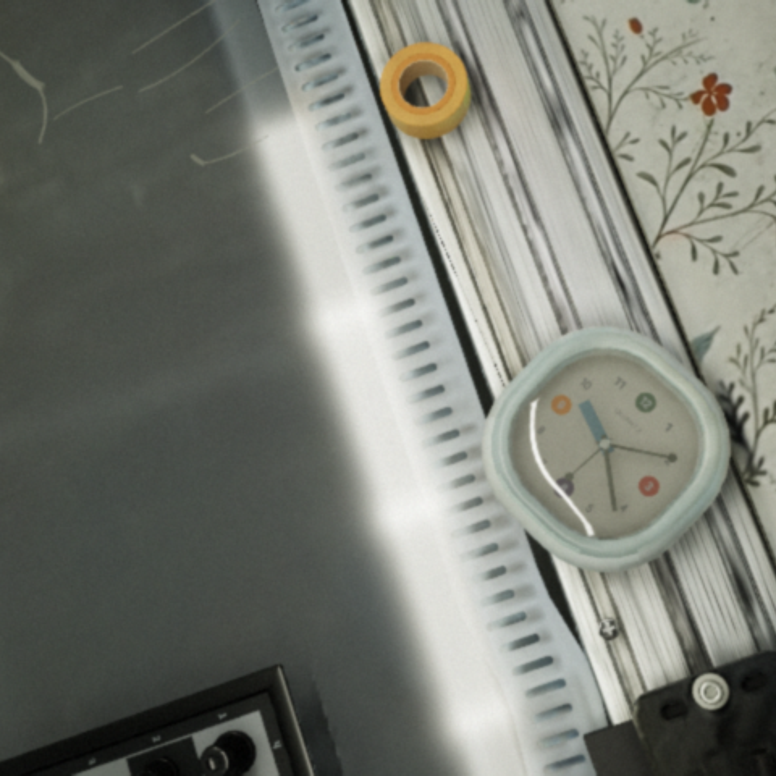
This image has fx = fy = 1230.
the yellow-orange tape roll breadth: 1.6 inches
